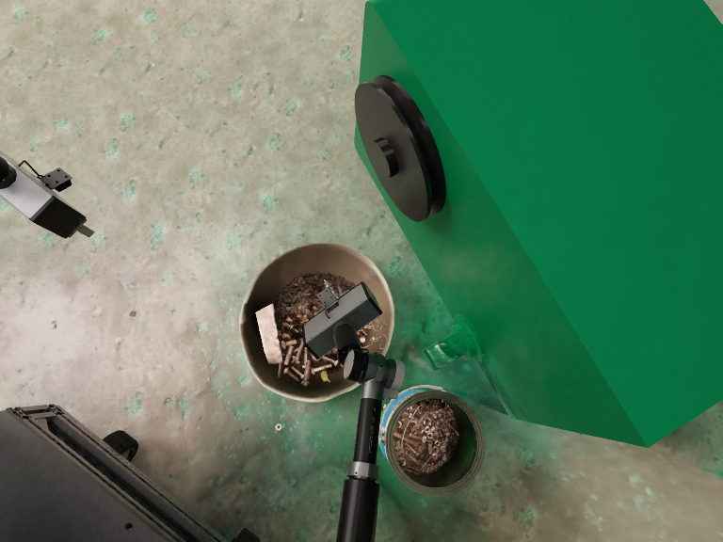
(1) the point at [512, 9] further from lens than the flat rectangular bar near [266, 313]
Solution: Nope
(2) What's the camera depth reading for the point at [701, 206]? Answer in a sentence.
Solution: That's 56.8 cm.
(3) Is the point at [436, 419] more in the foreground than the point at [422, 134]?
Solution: Nope
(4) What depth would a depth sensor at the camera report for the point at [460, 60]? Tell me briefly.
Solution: Depth: 59.4 cm.
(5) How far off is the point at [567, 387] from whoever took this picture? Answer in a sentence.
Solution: The depth is 61.1 cm.
